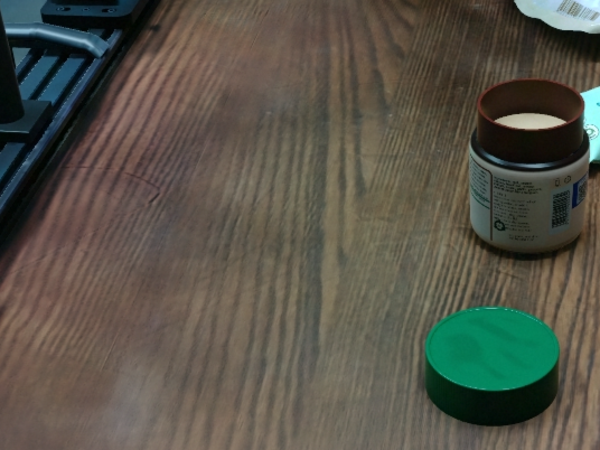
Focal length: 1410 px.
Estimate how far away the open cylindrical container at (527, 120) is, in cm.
80.9
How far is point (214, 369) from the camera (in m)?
0.737
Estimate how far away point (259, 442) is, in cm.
69.0
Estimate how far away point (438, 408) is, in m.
0.703
